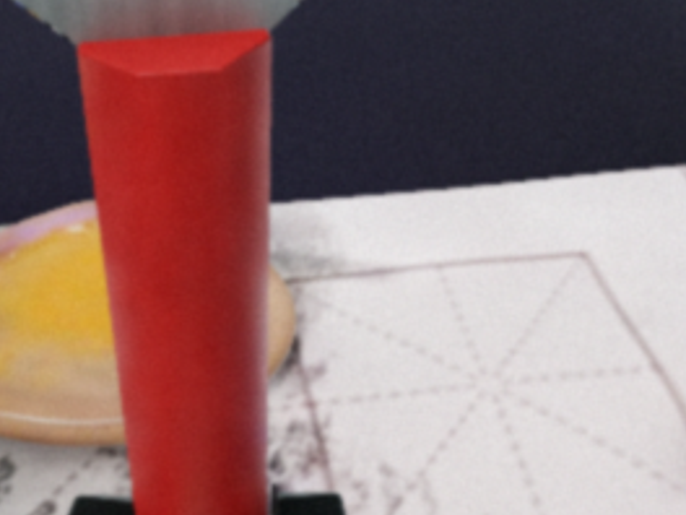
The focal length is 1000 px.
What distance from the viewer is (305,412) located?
28.3 cm

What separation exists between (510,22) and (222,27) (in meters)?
0.420

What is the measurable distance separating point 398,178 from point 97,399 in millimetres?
149

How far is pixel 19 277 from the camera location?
0.302m

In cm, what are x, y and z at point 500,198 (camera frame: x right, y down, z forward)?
(5.5, -2.1, 36.0)

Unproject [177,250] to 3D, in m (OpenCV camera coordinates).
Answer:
(-0.011, 0.000, 0.067)

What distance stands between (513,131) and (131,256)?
1.118 ft

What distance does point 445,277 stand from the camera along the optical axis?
12.93 inches

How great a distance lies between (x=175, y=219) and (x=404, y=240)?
277 millimetres

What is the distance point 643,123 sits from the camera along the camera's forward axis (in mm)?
404

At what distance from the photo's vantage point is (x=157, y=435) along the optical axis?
0.080 m

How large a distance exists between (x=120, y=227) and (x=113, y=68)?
1.3 cm

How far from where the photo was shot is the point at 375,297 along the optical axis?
319mm

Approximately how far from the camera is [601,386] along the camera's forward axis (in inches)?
11.72

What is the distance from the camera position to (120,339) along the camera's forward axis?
75 mm

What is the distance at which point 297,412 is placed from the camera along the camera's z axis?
0.283 metres

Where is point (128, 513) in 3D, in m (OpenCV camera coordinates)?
(-0.022, 0.026, 0.103)
